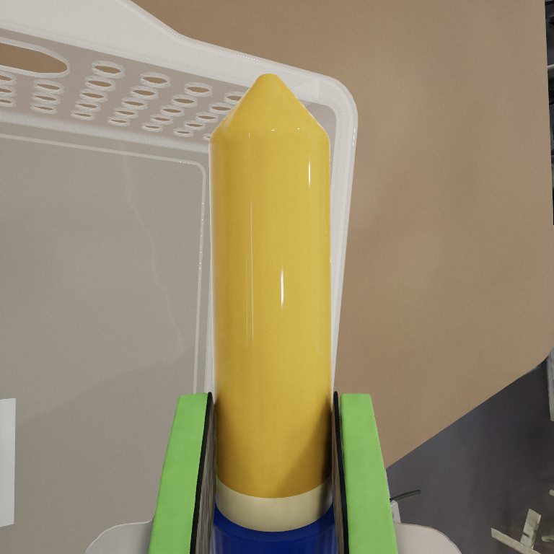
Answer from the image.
The spot at pixel (542, 14) is at a depth of 299 millimeters.
Comparing the spot at pixel (286, 49) and the spot at pixel (128, 549), the smaller distance from the camera belongs to the spot at pixel (128, 549).
Measured in 3D, the distance from the spot at pixel (423, 79) to the test tube located at (288, 291) is 216 millimeters.
